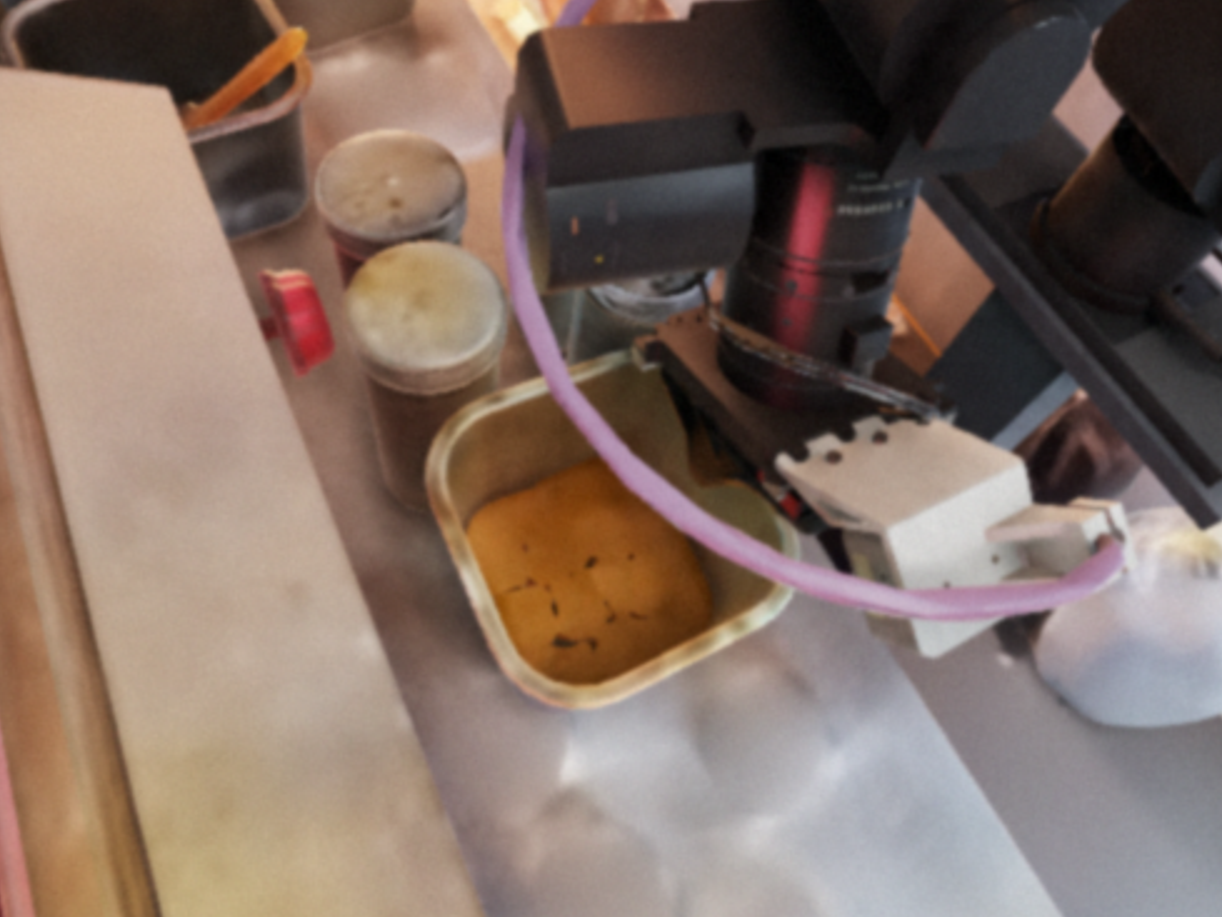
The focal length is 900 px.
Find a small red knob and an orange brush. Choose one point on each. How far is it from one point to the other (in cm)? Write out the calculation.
Small red knob: at (286, 293), depth ≈ 38.2 cm
Orange brush: at (286, 56), depth ≈ 46.3 cm
Gap across the image ≈ 13.0 cm
Depth gap = 46.3 - 38.2 = 8.1 cm
Distance = √(gap across the image² + depth gap²) = √(13.0² + 8.1²) = 15.3 cm
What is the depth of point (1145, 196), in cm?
34.2
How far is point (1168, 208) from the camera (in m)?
0.339
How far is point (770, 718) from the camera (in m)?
0.435
